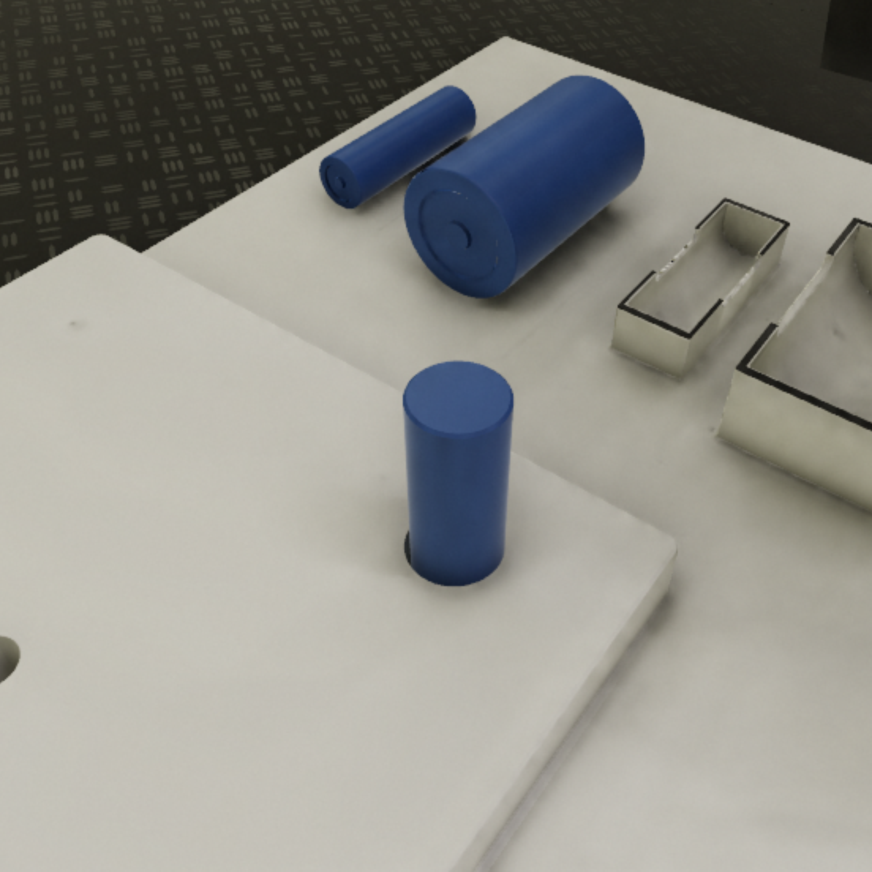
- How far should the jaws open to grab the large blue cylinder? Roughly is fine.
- about 3 centimeters
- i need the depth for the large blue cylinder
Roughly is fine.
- about 22 centimeters
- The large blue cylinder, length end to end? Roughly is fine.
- about 7 centimeters
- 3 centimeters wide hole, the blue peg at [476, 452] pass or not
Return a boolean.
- true
